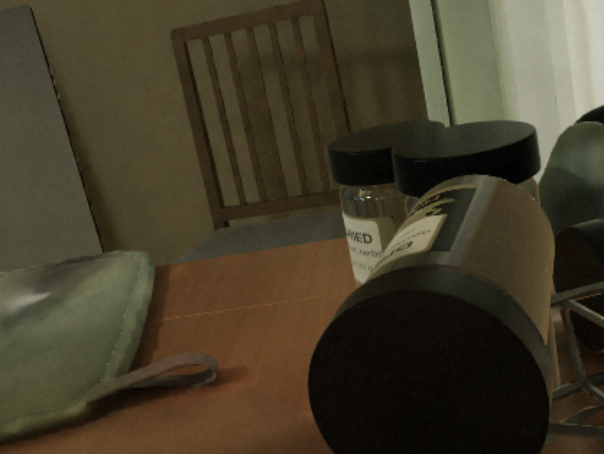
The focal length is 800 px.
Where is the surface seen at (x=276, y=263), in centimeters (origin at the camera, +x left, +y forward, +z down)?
(1.4, 43.5, 2.0)

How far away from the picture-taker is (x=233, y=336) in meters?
0.355

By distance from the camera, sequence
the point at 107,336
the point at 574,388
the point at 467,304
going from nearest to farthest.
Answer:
the point at 467,304 → the point at 574,388 → the point at 107,336

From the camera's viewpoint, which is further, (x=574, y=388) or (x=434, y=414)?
(x=574, y=388)

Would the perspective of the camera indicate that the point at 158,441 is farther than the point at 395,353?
Yes

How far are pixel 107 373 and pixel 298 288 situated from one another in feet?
0.354

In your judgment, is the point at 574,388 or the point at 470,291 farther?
the point at 574,388

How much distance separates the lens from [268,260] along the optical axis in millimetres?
442

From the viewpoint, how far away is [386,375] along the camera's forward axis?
0.468 feet

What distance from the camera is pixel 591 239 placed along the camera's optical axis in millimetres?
262

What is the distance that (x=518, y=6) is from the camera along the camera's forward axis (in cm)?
123.3

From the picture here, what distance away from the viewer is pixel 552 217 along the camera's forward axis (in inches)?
12.54

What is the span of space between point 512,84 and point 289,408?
1090mm

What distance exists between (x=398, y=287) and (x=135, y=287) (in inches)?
11.98

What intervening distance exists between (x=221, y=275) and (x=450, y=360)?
12.00 inches

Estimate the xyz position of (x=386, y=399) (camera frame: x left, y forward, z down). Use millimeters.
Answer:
(-15, 144, 31)

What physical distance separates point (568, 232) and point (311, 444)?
0.372 feet

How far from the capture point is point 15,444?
30.0cm

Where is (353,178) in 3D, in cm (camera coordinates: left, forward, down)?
(-1.8, 27.7, -1.7)

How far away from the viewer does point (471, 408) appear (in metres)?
0.139

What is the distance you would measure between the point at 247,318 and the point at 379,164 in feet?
0.425

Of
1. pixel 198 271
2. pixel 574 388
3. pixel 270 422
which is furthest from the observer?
pixel 198 271

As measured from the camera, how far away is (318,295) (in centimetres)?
38.0
